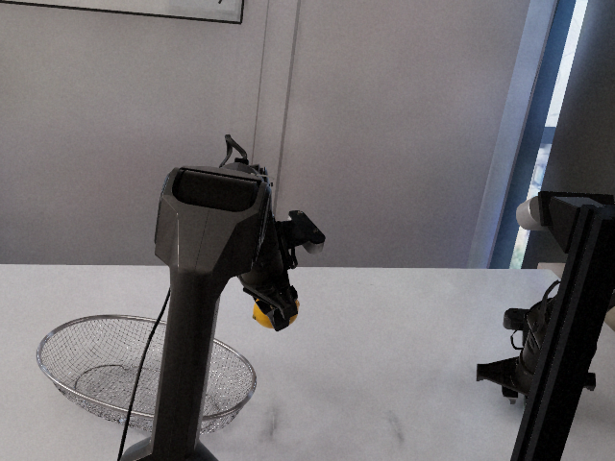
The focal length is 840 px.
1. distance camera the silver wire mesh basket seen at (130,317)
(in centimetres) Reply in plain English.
The depth is 124 centimeters.
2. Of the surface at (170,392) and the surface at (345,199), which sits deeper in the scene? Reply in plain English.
Looks like the surface at (345,199).
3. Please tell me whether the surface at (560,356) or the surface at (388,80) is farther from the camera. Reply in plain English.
I think the surface at (388,80).
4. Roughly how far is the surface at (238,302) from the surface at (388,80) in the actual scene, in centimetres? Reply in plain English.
My estimate is 75 centimeters.
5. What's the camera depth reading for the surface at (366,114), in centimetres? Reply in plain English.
Close to 198 centimeters.
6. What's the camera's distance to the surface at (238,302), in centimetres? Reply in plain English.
That's 147 centimeters.
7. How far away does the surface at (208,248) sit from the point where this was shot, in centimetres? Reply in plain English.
73 centimeters.
